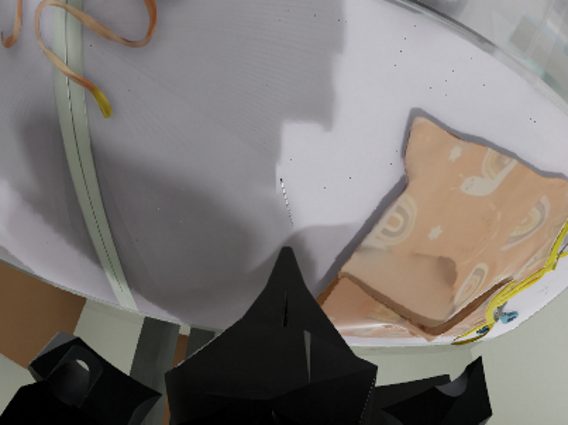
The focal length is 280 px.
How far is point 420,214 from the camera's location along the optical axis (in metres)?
0.155

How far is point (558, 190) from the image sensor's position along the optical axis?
0.139 meters

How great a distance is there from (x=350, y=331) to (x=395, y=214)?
172 mm

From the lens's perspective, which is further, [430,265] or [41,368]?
[430,265]

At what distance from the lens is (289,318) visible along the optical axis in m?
0.087

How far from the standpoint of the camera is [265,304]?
94 mm

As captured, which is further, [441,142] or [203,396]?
[441,142]

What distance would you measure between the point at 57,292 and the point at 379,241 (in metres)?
1.953

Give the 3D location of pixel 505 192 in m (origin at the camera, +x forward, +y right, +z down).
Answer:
(0.143, 0.144, -0.013)

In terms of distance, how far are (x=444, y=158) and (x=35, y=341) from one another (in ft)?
6.415

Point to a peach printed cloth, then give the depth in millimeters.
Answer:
(472, 232), 163 millimeters

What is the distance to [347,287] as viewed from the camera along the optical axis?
19.7cm

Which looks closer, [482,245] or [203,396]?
[203,396]

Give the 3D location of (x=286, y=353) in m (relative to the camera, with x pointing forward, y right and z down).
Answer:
(0.017, 0.000, 0.010)

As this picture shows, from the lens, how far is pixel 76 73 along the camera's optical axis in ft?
0.338

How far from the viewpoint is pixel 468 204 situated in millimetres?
151

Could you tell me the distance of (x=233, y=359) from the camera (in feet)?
0.057

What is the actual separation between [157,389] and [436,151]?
51.2 cm
